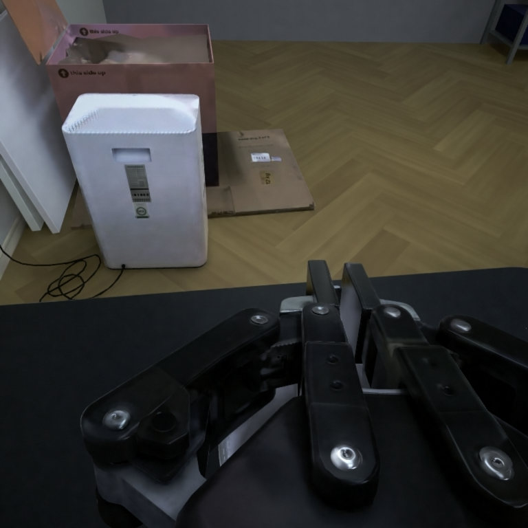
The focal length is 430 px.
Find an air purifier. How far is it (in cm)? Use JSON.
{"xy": [150, 137], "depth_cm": 110.2}
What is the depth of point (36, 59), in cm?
133.6
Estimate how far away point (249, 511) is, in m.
0.070
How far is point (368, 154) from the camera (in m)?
2.031
